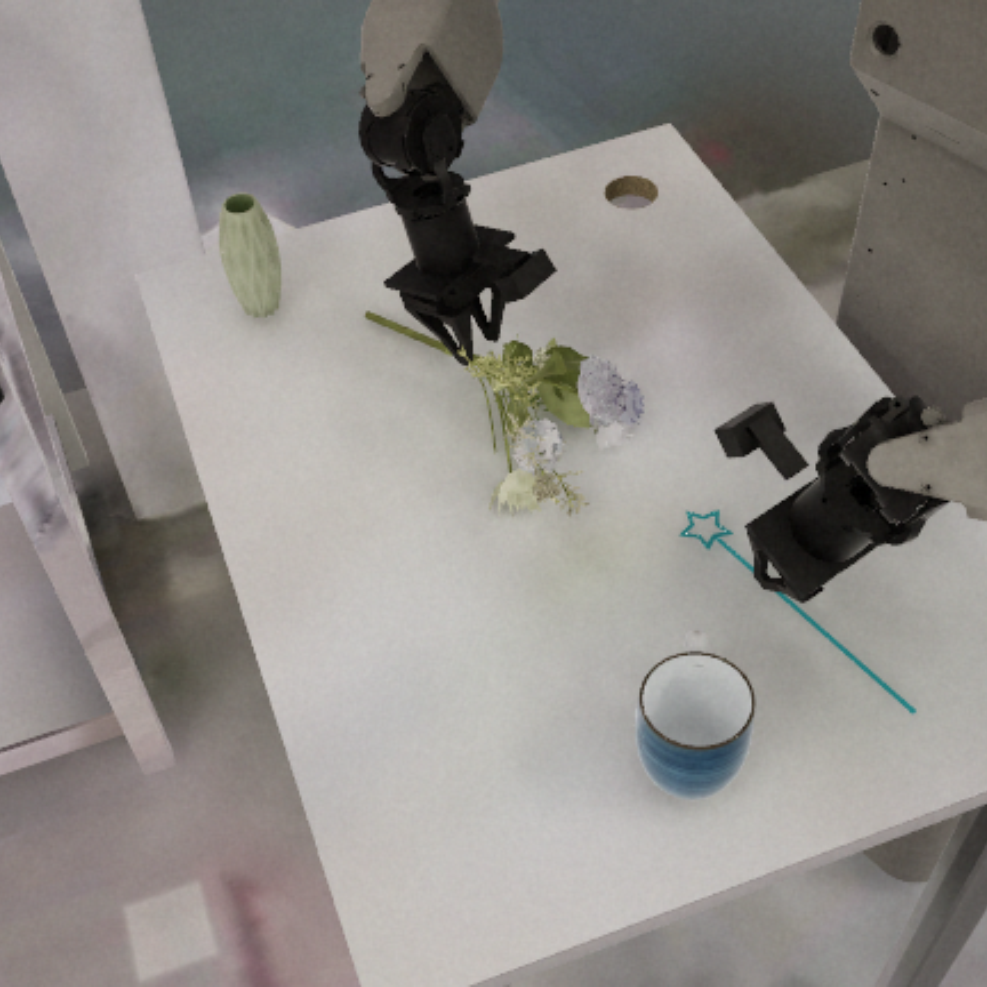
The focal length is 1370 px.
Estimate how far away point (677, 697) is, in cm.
99.5
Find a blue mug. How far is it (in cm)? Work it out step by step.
Pixel: (693, 732)
Opposite edges: (644, 769), (744, 674)
Apparent span = √((744 - 644)² + (769 - 674)²) = 138 px
Actual span ≈ 9.7 cm
Distance from the camera = focal length · actual span / apparent span = 1370 · 9.7 / 138 = 96.3 cm
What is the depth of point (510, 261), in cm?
111.3
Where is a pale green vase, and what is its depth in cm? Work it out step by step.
Pixel: (263, 273)
Opposite edges: (235, 194), (265, 317)
Apparent span = √((265 - 235)² + (317 - 194)²) = 127 px
Actual span ≈ 12.6 cm
Distance from the camera = focal length · actual span / apparent span = 1370 · 12.6 / 127 = 135.9 cm
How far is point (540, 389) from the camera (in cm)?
121.4
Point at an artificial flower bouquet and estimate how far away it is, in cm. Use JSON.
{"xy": [590, 391], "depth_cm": 114.2}
